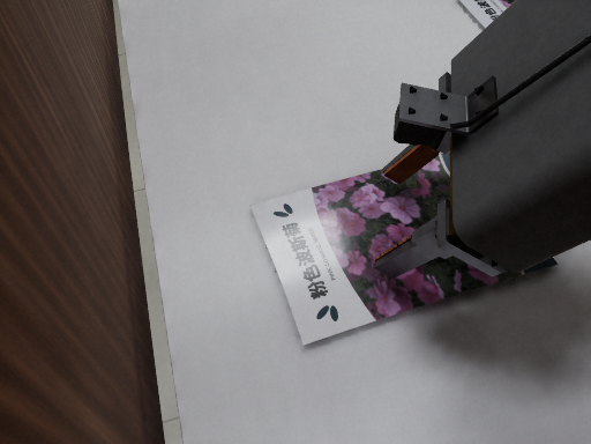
Operator: How far back from the lens is the spot at 131,434? Use inches.
Robot: ~10.1 inches.
Operator: what depth is the spot at 97,274 at
Use inches.
Robot: ~10.6 inches.
Operator: Which is more close to camera, the spot at 42,172 or the spot at 44,12?
Robot: The spot at 42,172.
Operator: What distance is the spot at 293,21 from the camera at? Use inches.
Robot: ~20.1 inches.
Operator: From this vantage point, how far off is the spot at 508,64? Use inches.
Robot: ~10.1 inches.
